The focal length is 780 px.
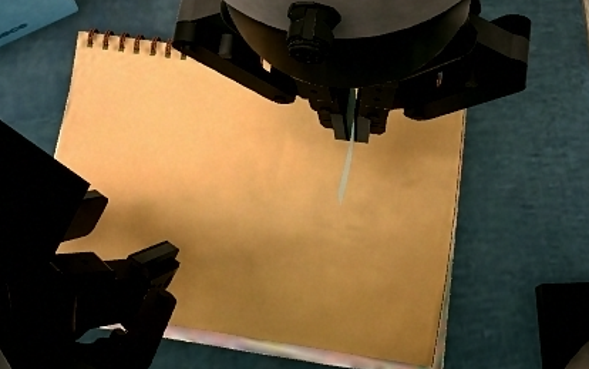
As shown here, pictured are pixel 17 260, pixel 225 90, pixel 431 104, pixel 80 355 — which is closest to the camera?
pixel 17 260

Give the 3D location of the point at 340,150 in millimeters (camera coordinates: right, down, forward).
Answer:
(24, -18, 397)

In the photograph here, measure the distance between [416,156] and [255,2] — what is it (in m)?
0.235

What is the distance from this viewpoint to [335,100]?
30.2 cm

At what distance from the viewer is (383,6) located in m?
0.163

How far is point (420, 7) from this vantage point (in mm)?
168

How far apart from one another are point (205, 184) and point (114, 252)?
5.6 centimetres

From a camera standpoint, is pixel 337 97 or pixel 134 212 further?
pixel 134 212

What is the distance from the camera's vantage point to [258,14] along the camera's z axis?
0.176 m

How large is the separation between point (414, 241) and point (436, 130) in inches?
2.34

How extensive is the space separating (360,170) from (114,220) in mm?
126

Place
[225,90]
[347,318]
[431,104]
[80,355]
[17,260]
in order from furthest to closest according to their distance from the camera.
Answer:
[225,90]
[347,318]
[431,104]
[80,355]
[17,260]

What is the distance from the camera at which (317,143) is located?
0.399 metres

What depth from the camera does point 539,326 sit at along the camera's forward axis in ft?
1.219

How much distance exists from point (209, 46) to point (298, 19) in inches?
4.60

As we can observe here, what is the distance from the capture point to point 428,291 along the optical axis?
0.375 metres

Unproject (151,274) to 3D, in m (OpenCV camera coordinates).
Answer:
(-0.060, 0.038, 0.331)

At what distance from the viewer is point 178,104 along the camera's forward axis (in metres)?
0.411

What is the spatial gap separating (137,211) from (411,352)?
0.504 feet

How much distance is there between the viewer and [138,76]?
0.417 metres

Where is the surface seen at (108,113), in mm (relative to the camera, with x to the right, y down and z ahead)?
(-96, -37, 413)

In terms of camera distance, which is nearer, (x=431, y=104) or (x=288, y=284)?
(x=431, y=104)
